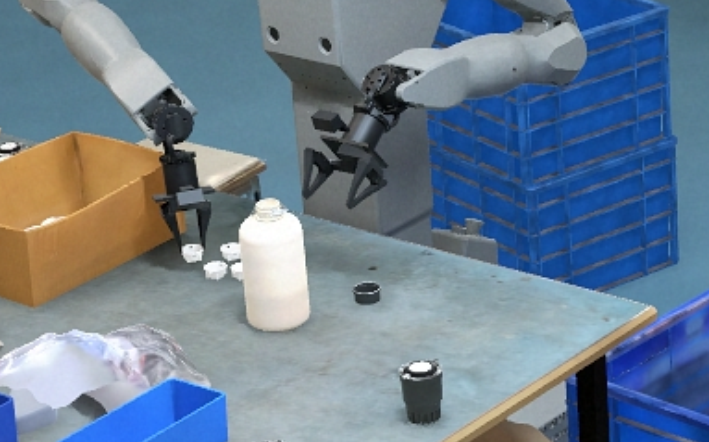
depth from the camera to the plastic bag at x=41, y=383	387 centimeters
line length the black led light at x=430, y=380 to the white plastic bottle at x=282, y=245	43 centimeters
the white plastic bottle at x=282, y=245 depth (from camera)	407 centimeters
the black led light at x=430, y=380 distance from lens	376 centimeters
